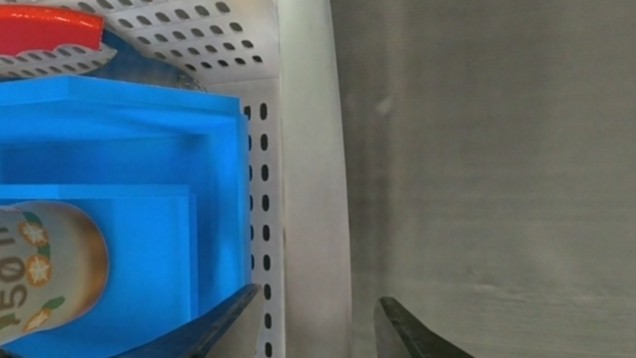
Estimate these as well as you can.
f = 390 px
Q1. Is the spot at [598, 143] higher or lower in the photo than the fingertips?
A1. higher

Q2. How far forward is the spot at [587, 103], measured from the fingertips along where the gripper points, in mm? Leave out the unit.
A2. 96

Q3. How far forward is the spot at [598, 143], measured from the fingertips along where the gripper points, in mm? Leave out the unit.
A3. 83

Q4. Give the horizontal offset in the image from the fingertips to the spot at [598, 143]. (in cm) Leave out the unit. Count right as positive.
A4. +13

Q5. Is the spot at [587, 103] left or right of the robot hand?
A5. right

